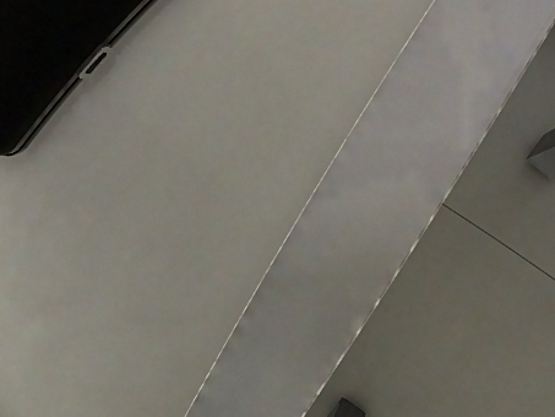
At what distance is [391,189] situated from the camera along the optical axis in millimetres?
73

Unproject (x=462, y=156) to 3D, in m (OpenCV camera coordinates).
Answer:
(0.024, -0.007, 0.070)

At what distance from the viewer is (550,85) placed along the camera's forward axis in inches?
26.26

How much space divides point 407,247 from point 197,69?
13.0 cm

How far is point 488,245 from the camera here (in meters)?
0.69

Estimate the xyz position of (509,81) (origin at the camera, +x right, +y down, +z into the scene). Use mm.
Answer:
(31, -18, 68)

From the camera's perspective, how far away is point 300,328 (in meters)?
0.08

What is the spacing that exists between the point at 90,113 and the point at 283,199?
0.08 metres

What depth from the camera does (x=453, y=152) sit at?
0.231 ft

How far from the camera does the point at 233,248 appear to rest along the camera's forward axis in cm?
18.0

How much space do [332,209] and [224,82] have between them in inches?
4.57

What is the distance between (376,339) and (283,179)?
60.6 cm

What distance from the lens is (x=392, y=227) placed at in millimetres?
73

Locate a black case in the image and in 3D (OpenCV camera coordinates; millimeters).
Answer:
[6, 37], at (-100, -66, 181)

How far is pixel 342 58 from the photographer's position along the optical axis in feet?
0.56
